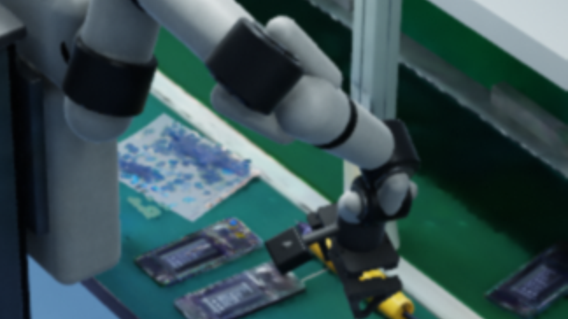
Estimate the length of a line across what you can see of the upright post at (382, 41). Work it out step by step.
Physical size ≈ 5.7 cm
Opposite edges: (352, 40), (399, 43)
Apparent size = √((399 − 352)² + (43 − 40)²) = 47 px
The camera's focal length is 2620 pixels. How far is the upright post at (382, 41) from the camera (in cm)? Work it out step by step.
Depth = focal length × physical size / apparent size = 2620 × 5.7 / 47 = 317.7 cm
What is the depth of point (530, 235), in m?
3.395
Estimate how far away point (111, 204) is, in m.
3.122
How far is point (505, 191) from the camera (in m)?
3.471
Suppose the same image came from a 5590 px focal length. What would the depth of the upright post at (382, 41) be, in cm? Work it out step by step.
Depth = focal length × physical size / apparent size = 5590 × 5.7 / 47 = 677.9 cm
